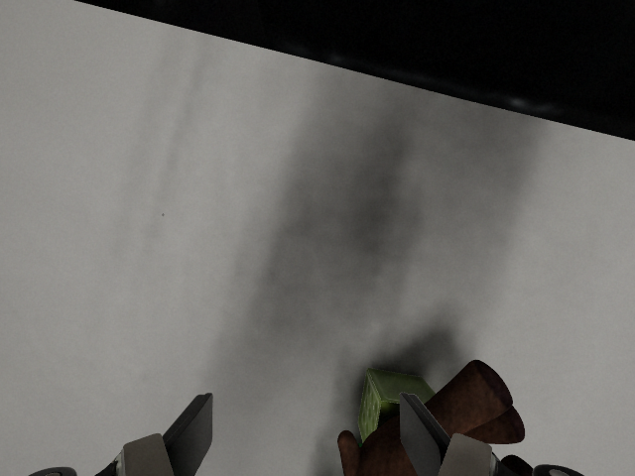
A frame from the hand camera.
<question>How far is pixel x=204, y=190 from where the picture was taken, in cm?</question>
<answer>25.3 centimetres.</answer>
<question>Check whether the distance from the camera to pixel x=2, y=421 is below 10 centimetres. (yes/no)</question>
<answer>No.</answer>
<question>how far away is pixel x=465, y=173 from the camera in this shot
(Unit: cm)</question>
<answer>25.8 centimetres.</answer>
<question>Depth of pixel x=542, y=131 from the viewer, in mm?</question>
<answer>260 millimetres.</answer>
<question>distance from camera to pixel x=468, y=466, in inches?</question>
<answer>2.6 inches.</answer>
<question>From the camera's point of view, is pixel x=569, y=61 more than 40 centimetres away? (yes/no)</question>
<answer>No.</answer>
